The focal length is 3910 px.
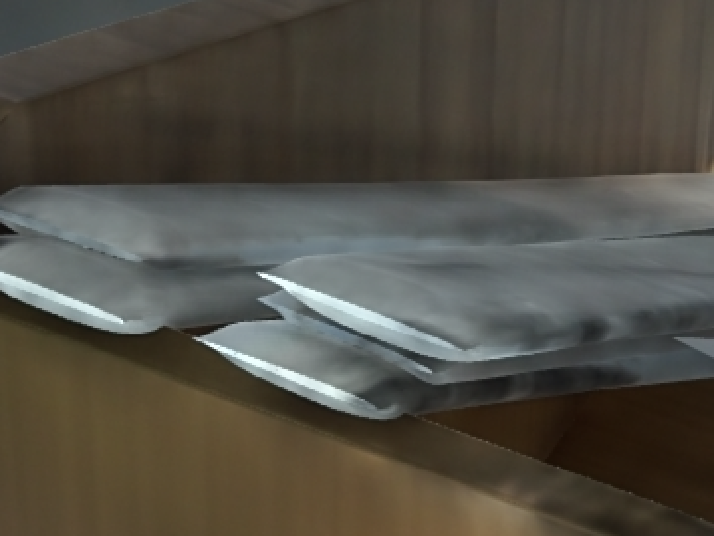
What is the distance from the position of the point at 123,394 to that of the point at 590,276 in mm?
48

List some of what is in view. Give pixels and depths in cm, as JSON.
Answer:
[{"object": "long white packet", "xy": [433, 211], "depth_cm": 36.7}]

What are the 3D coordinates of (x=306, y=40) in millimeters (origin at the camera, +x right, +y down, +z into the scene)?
(-5, -21, 357)

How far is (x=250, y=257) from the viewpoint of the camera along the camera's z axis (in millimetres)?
320

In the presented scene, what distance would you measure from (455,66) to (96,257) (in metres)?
0.10

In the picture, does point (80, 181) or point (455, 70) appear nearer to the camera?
point (80, 181)

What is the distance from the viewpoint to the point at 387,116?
38.3 centimetres

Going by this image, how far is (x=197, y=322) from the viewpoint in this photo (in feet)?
1.00

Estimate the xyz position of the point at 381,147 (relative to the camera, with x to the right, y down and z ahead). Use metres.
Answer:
(0.002, -0.012, 0.384)

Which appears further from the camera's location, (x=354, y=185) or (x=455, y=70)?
(x=455, y=70)

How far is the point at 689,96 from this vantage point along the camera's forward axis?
473 mm

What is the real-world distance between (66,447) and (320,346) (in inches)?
1.00

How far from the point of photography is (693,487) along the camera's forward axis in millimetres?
460

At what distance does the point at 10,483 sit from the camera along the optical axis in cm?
31.3

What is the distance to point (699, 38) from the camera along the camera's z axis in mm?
469

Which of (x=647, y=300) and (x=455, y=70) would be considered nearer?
(x=647, y=300)

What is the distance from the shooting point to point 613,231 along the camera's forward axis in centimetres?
41.0

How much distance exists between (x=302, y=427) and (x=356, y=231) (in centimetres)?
5.4
